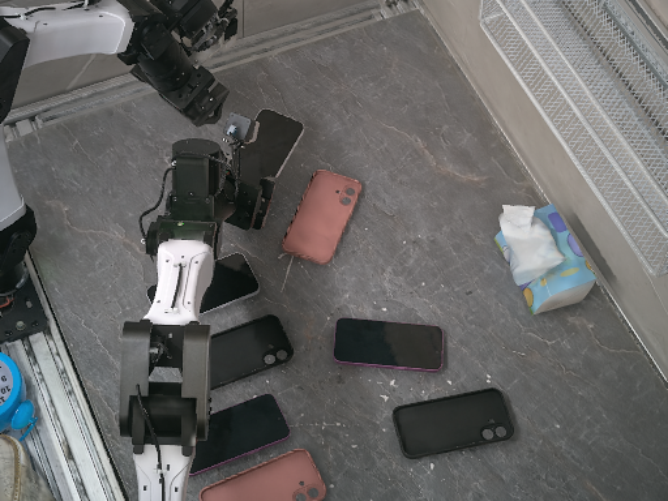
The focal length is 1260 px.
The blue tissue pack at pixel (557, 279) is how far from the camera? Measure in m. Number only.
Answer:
1.71
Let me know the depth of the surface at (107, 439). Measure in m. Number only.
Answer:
1.61
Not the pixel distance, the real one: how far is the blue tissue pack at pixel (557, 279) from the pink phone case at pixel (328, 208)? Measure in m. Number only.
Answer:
0.35
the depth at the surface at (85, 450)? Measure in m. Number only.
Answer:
1.60
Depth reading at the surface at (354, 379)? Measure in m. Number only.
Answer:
1.68
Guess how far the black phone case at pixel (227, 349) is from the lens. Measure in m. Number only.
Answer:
1.69
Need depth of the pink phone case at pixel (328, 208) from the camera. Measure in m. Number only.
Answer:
1.82
